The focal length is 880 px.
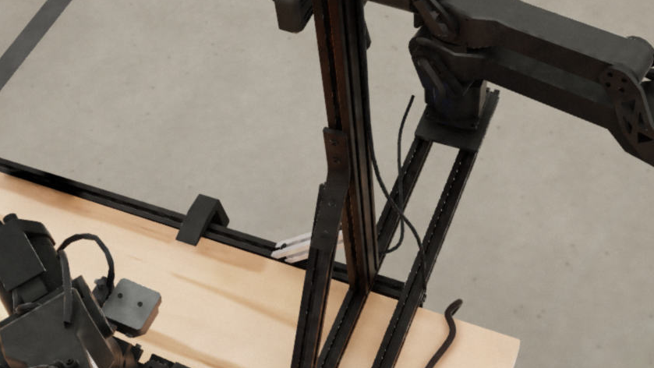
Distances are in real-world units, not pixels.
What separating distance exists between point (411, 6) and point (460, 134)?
0.19 m

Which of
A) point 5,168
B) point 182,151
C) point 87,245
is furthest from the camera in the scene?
point 182,151

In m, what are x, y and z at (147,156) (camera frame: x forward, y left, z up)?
(2.183, 0.442, 0.068)

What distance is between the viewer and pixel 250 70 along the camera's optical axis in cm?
231.2

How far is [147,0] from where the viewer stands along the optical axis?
2498 millimetres

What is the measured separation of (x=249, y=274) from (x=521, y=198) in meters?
1.14

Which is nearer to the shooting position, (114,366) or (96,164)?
(114,366)

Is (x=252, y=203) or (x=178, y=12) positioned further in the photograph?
(x=178, y=12)

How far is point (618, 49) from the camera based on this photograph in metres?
0.85

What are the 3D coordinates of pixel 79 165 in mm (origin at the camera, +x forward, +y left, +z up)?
(2187, 612, 45)

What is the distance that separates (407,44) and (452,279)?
2.300 feet

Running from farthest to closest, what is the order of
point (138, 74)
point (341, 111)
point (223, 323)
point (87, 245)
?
point (138, 74) > point (87, 245) > point (223, 323) > point (341, 111)

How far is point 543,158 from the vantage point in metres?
2.07

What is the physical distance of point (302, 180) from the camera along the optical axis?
6.885ft

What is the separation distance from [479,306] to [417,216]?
0.858 feet

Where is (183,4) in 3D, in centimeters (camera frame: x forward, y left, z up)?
(247.5, 40.0, 50.1)

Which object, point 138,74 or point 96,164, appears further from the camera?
point 138,74

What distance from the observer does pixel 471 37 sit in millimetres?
914

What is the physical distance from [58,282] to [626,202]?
1553 millimetres

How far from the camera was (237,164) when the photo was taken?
7.029ft

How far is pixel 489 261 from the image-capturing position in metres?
1.93

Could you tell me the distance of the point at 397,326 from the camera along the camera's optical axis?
94.1 centimetres

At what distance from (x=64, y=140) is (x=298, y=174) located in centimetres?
61.4
